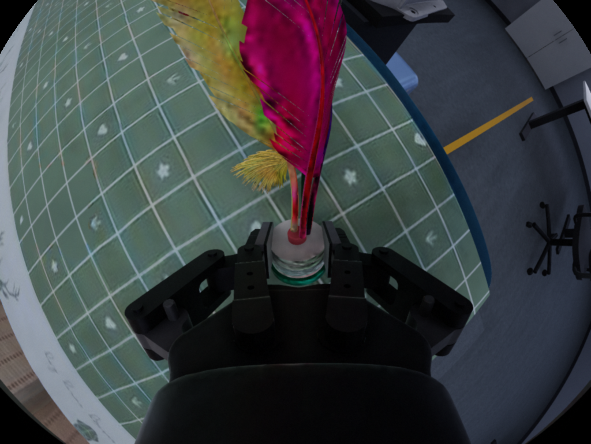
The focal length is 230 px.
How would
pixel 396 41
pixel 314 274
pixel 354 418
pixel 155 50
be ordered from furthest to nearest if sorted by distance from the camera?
pixel 396 41 > pixel 155 50 > pixel 314 274 > pixel 354 418

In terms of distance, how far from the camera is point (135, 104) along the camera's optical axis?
0.628 feet

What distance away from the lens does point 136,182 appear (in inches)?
7.50

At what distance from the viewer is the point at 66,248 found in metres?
0.176

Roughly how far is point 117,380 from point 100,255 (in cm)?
15.5

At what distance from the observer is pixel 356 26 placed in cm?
24.6

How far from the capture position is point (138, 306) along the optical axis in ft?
0.226

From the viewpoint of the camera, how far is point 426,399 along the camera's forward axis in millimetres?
24

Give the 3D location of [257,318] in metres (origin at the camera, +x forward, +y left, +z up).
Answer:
(0.061, 0.011, -0.027)

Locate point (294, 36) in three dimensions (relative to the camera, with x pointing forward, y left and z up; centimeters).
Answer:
(6.2, 0.0, 6.2)

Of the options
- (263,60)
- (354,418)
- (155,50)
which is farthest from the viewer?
(155,50)

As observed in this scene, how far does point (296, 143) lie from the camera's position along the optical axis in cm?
9.6

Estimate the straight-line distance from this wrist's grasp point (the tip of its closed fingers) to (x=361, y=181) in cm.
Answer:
9.9

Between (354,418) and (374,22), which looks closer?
(354,418)

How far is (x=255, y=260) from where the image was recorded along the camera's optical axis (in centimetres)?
10.6

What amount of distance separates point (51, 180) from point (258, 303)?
1.049 ft

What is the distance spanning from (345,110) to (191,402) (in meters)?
0.246

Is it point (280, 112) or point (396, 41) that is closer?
point (280, 112)

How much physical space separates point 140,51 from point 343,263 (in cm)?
32.9

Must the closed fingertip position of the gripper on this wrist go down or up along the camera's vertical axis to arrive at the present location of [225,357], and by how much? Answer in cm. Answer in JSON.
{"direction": "down", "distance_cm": 2.7}

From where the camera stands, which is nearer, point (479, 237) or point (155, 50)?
point (155, 50)

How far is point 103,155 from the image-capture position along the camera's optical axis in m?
0.186

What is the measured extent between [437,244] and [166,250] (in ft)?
0.905

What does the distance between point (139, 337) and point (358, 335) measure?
7.8cm

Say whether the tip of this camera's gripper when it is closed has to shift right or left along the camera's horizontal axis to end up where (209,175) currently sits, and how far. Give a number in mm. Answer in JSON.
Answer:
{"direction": "left", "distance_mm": 79}

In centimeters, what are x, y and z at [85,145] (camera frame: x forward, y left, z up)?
(18.2, 24.1, 8.7)

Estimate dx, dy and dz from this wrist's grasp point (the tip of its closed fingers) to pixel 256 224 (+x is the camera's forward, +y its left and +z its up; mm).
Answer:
(47, 36, 9)
